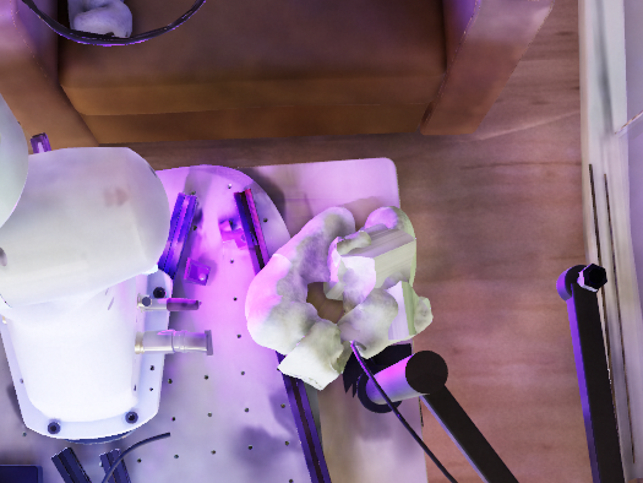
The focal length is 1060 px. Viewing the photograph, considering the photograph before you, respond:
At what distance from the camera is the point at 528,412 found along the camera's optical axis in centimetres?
191.2

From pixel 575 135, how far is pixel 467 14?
2.274 feet

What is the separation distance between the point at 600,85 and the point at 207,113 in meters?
0.745

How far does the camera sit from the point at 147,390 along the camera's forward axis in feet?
3.631

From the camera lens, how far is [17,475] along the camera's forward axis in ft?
3.604

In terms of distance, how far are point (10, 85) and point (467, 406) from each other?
0.959 meters

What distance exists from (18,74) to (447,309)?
0.874 metres

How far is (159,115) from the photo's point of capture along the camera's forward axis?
1722 mm

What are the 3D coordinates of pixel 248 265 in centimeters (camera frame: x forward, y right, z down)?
(118.4, -8.2, 2.7)

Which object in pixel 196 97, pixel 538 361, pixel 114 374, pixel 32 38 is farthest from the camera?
pixel 538 361

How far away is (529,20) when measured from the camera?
53.50 inches

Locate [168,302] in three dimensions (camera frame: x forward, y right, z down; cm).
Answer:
(108.4, -15.6, 6.2)

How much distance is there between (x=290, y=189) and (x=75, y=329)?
32.5 cm

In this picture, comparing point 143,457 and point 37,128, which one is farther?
point 37,128

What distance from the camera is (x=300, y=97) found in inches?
64.61

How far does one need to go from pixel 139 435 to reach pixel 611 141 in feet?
3.782

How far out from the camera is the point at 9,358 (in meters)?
1.108

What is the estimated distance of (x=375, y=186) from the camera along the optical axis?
121.4 centimetres

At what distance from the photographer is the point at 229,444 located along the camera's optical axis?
45.09 inches

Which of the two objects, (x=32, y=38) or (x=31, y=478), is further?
(x=32, y=38)

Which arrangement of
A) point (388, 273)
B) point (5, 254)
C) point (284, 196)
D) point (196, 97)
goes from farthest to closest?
point (196, 97) → point (284, 196) → point (388, 273) → point (5, 254)

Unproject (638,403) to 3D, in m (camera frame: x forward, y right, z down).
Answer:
(1.867, 0.560, 0.287)

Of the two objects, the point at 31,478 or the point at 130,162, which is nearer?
the point at 130,162
